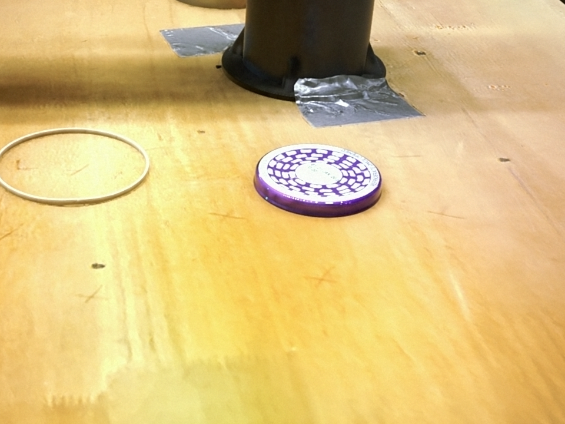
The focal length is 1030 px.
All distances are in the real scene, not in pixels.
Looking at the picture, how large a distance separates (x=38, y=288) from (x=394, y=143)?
23.2 centimetres

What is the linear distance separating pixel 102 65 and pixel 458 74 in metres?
0.231

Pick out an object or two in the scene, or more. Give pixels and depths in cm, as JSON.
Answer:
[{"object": "rubber band", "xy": [113, 195], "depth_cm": 50.7}]

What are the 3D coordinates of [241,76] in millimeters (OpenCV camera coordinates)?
(-25, -84, 638)

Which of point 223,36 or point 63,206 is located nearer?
point 63,206

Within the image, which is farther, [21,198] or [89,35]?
[89,35]

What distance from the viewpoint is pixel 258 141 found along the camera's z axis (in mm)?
573

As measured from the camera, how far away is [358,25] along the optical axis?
62.4 centimetres

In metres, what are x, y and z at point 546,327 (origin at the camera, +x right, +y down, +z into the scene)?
(0.113, 0.049, 0.443)

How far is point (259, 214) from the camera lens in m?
0.507

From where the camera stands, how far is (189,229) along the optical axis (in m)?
0.489

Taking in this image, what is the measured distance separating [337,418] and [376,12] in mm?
448

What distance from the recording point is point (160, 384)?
393 mm

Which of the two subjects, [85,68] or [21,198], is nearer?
[21,198]

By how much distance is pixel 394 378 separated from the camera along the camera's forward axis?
40.6 centimetres

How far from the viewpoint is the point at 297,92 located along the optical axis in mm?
620

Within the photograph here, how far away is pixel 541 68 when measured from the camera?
2.279 feet

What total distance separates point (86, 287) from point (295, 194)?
120 mm
